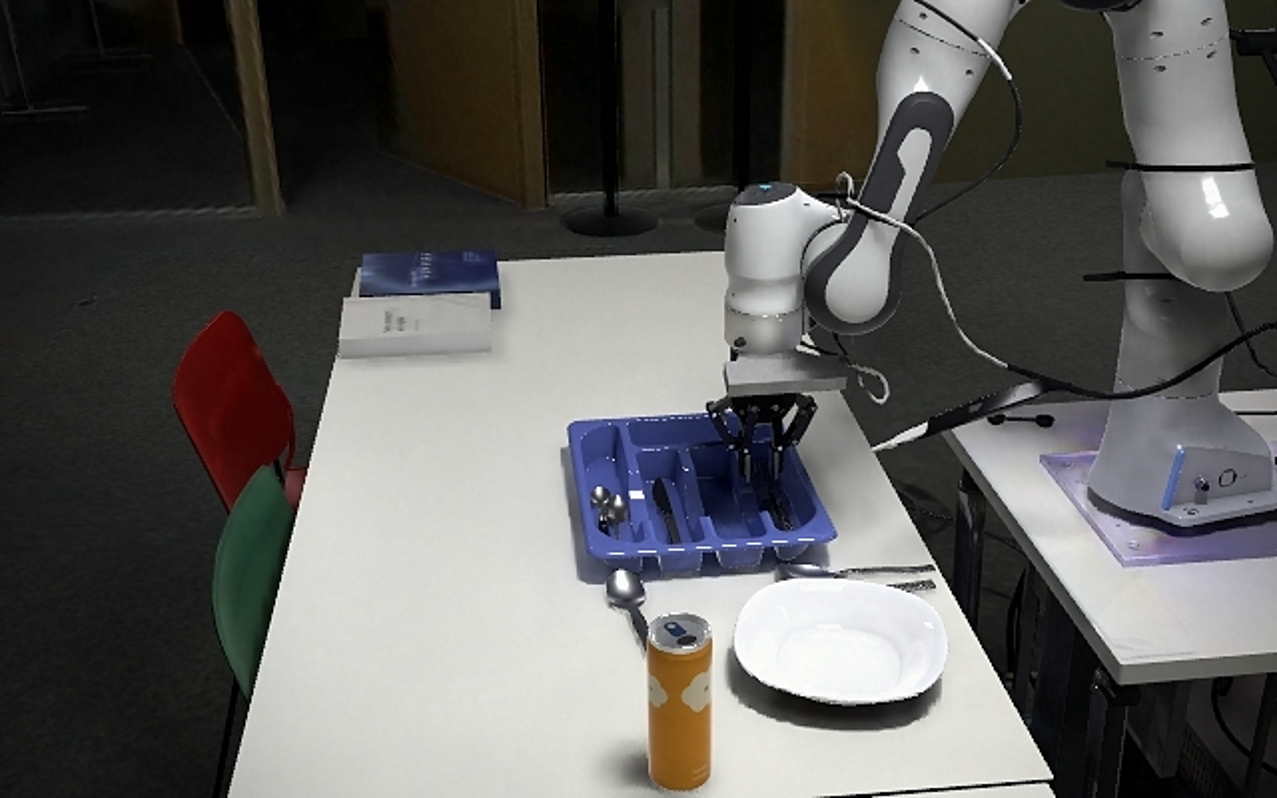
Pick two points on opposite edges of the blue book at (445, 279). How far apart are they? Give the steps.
Actual span: about 23.4 cm
Edge pixels: (361, 279), (498, 279)
Span in pixels = 498 - 361 = 137 px
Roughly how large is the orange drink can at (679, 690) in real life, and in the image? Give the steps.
Actual span: about 16.3 cm
Edge pixels: (679, 612), (679, 792)
Span in pixels = 792 - 612 = 180 px
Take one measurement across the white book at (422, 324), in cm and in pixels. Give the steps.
Actual span: about 23.7 cm
Edge pixels: (339, 328), (490, 322)
Span in pixels = sqrt((490 - 339)^2 + (328 - 322)^2) = 151 px
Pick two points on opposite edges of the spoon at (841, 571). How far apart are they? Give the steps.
Actual span: about 17.4 cm
Edge pixels: (780, 571), (933, 571)
Span in pixels = 933 - 780 = 153 px
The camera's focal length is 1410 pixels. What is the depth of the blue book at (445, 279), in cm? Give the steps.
Distance = focal length * actual span / span in pixels = 1410 * 23.4 / 137 = 240.8 cm
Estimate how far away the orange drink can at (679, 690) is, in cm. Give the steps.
Distance = focal length * actual span / span in pixels = 1410 * 16.3 / 180 = 127.7 cm
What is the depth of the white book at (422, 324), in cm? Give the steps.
Distance = focal length * actual span / span in pixels = 1410 * 23.7 / 151 = 221.3 cm
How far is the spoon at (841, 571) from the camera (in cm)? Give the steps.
Distance = focal length * actual span / span in pixels = 1410 * 17.4 / 153 = 160.4 cm
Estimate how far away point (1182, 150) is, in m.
1.438
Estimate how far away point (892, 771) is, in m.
1.293
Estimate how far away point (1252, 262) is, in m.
1.420
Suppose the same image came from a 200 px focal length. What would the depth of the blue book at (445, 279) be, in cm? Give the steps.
Distance = focal length * actual span / span in pixels = 200 * 23.4 / 137 = 34.2 cm
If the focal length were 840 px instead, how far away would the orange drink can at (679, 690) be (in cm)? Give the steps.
Distance = focal length * actual span / span in pixels = 840 * 16.3 / 180 = 76.1 cm
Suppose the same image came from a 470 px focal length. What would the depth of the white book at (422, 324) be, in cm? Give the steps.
Distance = focal length * actual span / span in pixels = 470 * 23.7 / 151 = 73.8 cm
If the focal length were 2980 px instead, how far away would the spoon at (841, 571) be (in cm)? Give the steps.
Distance = focal length * actual span / span in pixels = 2980 * 17.4 / 153 = 338.9 cm
